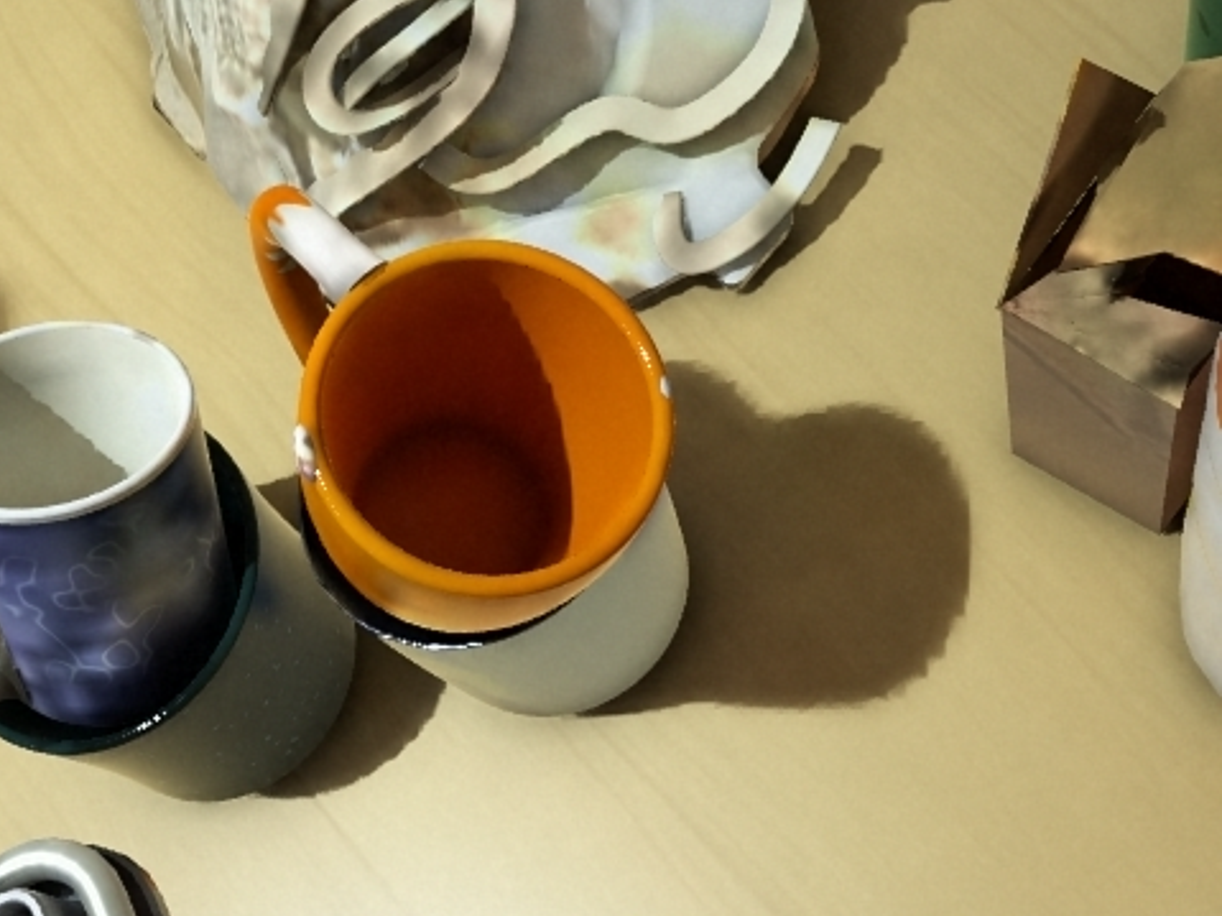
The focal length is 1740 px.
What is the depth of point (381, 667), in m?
0.554
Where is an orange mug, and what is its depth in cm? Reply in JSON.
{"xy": [531, 475], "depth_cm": 47.5}
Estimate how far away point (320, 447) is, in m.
0.387
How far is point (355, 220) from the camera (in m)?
0.547
